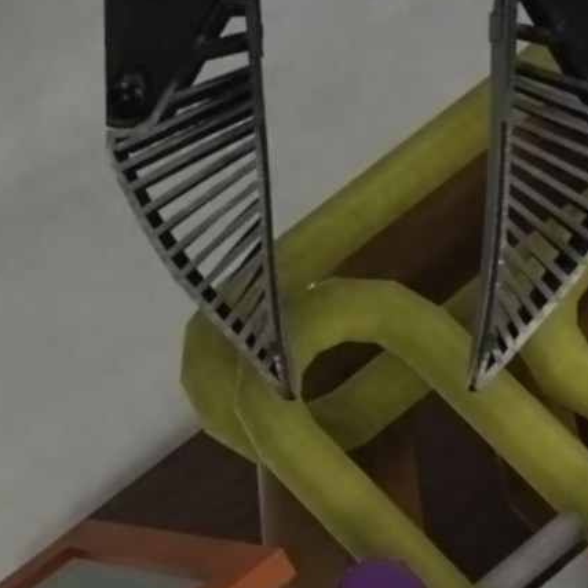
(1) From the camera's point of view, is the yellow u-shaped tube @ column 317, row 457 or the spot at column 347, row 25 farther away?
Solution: The spot at column 347, row 25.
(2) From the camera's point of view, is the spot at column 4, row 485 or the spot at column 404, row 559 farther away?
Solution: The spot at column 4, row 485.
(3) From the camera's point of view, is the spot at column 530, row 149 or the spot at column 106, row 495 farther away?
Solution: The spot at column 106, row 495.
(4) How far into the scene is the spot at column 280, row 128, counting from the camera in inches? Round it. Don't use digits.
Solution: Twenty-six inches.
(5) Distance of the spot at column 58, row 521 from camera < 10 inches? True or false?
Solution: False.
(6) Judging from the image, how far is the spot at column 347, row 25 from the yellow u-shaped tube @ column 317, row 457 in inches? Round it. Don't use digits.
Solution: Ten inches.
